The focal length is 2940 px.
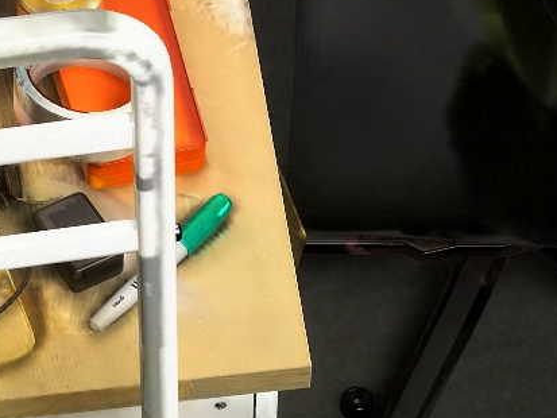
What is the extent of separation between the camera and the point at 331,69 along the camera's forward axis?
8.939 ft

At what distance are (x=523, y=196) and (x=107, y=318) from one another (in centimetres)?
75.0

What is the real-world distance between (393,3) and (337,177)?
0.215 metres

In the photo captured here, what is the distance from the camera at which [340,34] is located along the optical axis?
108.28 inches

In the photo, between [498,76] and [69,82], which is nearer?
[69,82]

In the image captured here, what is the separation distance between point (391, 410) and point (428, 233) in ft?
1.086

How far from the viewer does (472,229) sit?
265.9 centimetres

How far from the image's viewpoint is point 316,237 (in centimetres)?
271.5

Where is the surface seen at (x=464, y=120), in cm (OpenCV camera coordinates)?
(17.0, -8.1, 269.3)

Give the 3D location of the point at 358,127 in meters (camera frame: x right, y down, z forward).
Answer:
(0.073, -0.075, 2.684)

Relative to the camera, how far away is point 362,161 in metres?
2.661

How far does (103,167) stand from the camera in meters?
2.040

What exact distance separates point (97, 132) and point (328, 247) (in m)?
1.122

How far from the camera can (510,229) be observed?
8.716ft

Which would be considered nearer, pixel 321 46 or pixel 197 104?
pixel 197 104

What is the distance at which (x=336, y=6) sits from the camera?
2771 mm
